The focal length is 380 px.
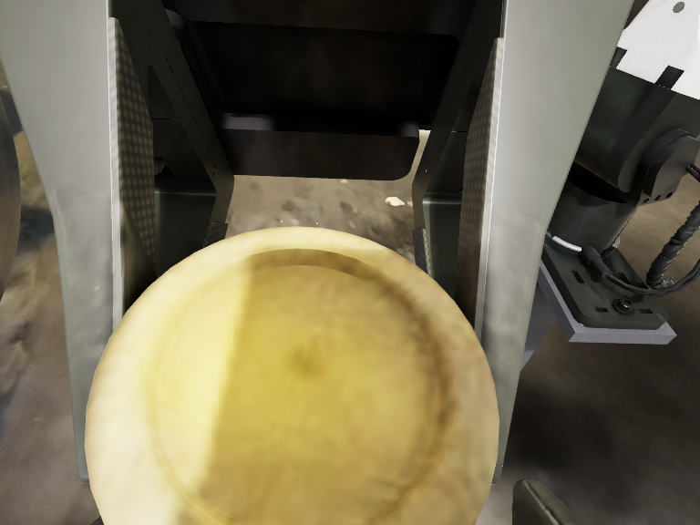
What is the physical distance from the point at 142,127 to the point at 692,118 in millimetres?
325

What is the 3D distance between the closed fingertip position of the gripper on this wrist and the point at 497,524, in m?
0.576

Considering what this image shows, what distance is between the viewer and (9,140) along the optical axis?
1.182ft

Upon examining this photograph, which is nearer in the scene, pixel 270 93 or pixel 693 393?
pixel 270 93

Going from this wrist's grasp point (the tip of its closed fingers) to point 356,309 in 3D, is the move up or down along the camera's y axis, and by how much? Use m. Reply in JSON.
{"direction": "up", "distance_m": 0.051}

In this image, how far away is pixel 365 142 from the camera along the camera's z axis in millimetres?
99

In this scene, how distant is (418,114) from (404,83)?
0.43 inches

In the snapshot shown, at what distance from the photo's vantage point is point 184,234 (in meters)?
0.084

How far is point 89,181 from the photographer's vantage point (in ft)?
0.161

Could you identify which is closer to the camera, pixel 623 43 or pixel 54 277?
pixel 623 43

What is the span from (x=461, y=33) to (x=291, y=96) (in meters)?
0.041

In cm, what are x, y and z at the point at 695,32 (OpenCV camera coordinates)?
(19.7, -13.1, 21.7)

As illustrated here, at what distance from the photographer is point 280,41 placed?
0.078 meters

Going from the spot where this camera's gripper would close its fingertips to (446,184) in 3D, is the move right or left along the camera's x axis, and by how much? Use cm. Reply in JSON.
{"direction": "right", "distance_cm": 2.5}

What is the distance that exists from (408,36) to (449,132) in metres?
0.022

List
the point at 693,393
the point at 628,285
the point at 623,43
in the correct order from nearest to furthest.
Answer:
the point at 623,43, the point at 628,285, the point at 693,393

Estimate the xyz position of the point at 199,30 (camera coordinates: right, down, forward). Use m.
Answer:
(-0.030, -0.046, 0.076)

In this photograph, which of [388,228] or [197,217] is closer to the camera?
[197,217]

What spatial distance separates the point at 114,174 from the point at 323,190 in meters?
1.094

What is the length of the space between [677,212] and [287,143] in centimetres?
146.5

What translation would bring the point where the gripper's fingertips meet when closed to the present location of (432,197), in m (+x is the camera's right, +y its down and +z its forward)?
(0.023, -0.074, 0.002)

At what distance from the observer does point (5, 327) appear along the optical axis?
708mm

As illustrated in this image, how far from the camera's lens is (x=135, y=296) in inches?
2.05

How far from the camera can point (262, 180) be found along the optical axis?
1139mm

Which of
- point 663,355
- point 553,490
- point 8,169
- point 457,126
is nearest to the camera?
point 457,126

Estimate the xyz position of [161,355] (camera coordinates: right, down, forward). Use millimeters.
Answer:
(-23, 11, 46)

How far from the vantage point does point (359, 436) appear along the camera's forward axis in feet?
0.139
